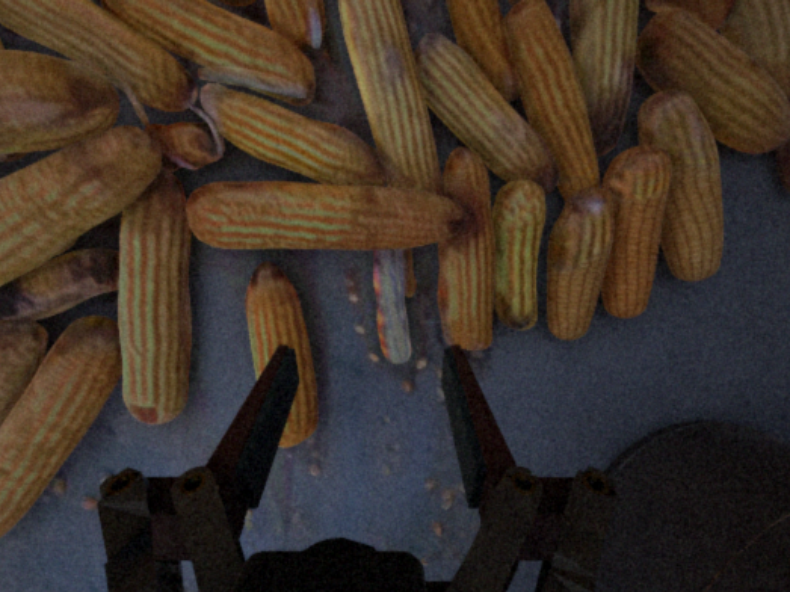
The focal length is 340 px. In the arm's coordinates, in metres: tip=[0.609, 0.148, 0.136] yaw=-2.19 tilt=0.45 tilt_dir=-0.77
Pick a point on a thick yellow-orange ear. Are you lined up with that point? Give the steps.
Thick yellow-orange ear: pixel (8, 497)
Going straight down, the gripper lands at: (365, 322)
Offset right in the image: about -0.268 m
Offset up in the image: about -0.126 m
Image right, in the arm's axes = (cos(yaw), sin(yaw)) = (cos(-2.19), sin(-2.19)) = (-0.580, -0.814)
Image up, in the arm's axes = (-sin(yaw), cos(yaw)) = (0.814, -0.580)
Move = offset right * image right + offset up * image up = -0.268 * (-0.580, -0.814) + (-0.126) * (0.814, -0.580) = (0.053, 0.291) m
Goal = tip + move = (0.609, 0.148) + (0.053, 0.291) = (0.662, 0.439) m
Length of the move = sqrt(0.053^2 + 0.291^2) = 0.296 m
Lined up (within 0.02 m)? 0.296 >= 0.02, so no
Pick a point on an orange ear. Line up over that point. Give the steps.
Orange ear: pixel (559, 123)
Going straight down, the gripper lands at: (365, 322)
Offset right in the image: about 0.162 m
Offset up in the image: about 0.171 m
Image right, in the arm's axes = (cos(yaw), sin(yaw)) = (cos(-2.19), sin(-2.19)) = (-0.580, -0.814)
Image up, in the arm's axes = (-sin(yaw), cos(yaw)) = (0.814, -0.580)
Move = offset right * image right + offset up * image up = 0.162 * (-0.580, -0.814) + 0.171 * (0.814, -0.580) = (0.045, -0.231) m
Goal = tip + move = (0.609, 0.148) + (0.045, -0.231) = (0.654, -0.083) m
Length of the move = sqrt(0.045^2 + (-0.231)^2) = 0.235 m
Already lined up (within 0.02 m)? 0.235 >= 0.02, so no
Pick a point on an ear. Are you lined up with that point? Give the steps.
Ear: pixel (681, 118)
Going straight down, the gripper lands at: (365, 322)
Offset right in the image: about 0.265 m
Offset up in the image: about 0.175 m
Image right, in the arm's axes = (cos(yaw), sin(yaw)) = (cos(-2.19), sin(-2.19)) = (-0.580, -0.814)
Image up, in the arm's axes = (-sin(yaw), cos(yaw)) = (0.814, -0.580)
Move = offset right * image right + offset up * image up = 0.265 * (-0.580, -0.814) + 0.175 * (0.814, -0.580) = (-0.011, -0.317) m
Goal = tip + move = (0.609, 0.148) + (-0.011, -0.317) = (0.598, -0.169) m
Length of the move = sqrt((-0.011)^2 + (-0.317)^2) = 0.317 m
Lined up (within 0.02 m)? 0.317 >= 0.02, so no
